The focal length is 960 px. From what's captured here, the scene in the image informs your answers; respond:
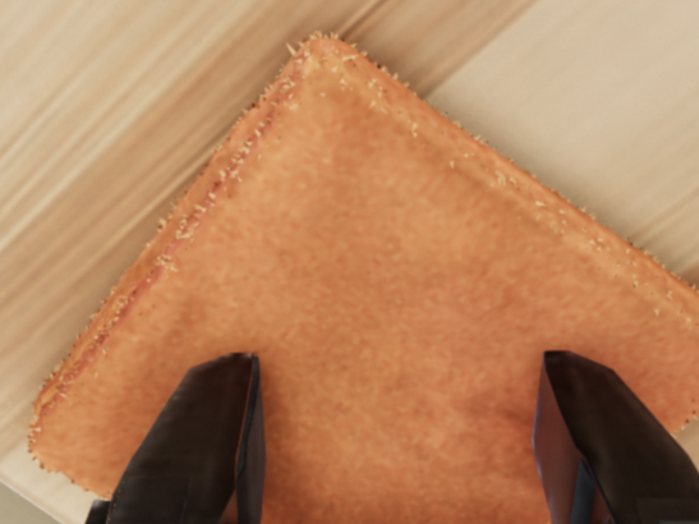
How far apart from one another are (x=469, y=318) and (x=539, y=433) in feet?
0.084

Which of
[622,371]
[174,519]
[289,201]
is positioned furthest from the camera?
[622,371]

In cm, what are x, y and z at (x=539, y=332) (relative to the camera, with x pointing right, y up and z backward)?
(3.5, -1.3, -17.5)

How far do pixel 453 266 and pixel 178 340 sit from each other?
0.051m

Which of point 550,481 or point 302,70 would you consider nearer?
point 302,70

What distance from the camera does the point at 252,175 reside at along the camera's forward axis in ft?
0.508

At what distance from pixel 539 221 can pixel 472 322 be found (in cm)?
2.2

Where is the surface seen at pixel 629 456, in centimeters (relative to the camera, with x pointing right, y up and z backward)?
(4.3, -3.0, -14.6)

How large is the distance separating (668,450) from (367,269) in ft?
0.187

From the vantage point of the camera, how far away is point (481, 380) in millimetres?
177

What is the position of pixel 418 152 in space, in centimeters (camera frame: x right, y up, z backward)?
(1.1, 1.8, -15.5)

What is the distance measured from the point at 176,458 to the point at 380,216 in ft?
0.167

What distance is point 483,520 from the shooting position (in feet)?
0.636

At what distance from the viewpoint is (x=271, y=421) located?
0.604 feet

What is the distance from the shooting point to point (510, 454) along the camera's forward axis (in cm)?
18.6

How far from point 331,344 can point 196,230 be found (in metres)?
0.033

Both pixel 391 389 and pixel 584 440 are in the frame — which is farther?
pixel 391 389

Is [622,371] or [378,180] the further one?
[622,371]

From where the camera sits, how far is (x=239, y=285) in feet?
0.551

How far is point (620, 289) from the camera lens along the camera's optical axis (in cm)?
16.9

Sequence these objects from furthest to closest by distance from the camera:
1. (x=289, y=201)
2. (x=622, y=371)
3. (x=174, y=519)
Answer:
1. (x=622, y=371)
2. (x=289, y=201)
3. (x=174, y=519)

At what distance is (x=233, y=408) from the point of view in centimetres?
15.8

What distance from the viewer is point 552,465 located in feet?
0.542
